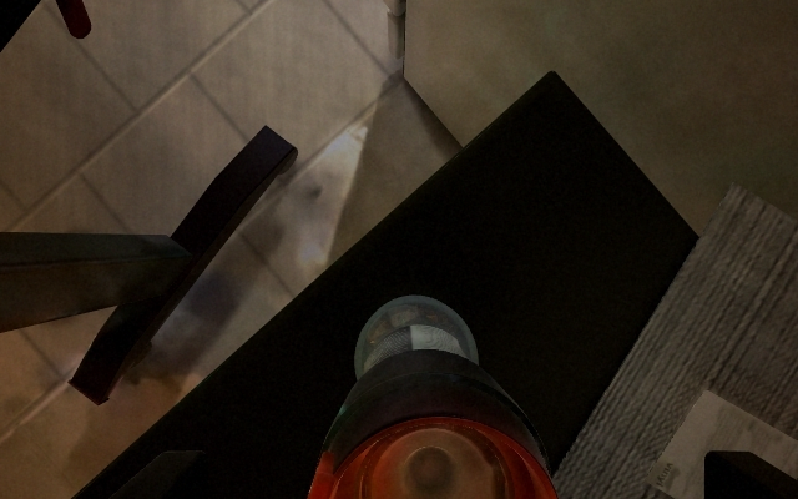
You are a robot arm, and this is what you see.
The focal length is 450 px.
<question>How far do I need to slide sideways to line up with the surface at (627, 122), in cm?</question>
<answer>Right: 18.8 cm.</answer>
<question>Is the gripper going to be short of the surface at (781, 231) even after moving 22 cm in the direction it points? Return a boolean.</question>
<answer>False</answer>
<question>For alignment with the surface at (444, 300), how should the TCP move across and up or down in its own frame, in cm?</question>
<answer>Right: 0.9 cm, up: 2.2 cm.</answer>
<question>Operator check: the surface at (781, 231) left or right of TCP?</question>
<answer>Right.</answer>
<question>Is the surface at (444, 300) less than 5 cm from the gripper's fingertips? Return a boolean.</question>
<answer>False</answer>
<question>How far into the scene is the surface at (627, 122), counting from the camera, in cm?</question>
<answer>38.9 cm.</answer>
